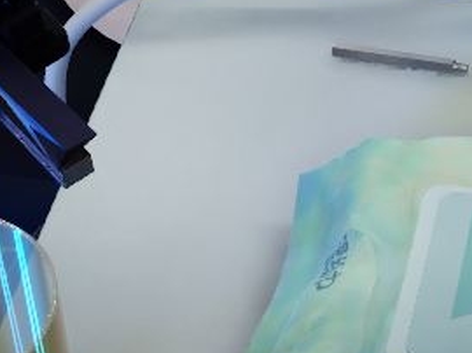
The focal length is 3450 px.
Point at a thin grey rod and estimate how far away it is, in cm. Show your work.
Location: (397, 56)
Edge pixels: (332, 49), (468, 68)
Size in pixels = sqrt((468 - 332)^2 + (68 - 49)^2) = 137 px
Actual size ≈ 5.1 cm
Depth = focal length * actual size / size in pixels = 3450 * 5.1 / 137 = 128.4 cm
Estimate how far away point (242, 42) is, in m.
1.271
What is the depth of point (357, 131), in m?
1.231
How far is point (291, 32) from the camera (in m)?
1.272
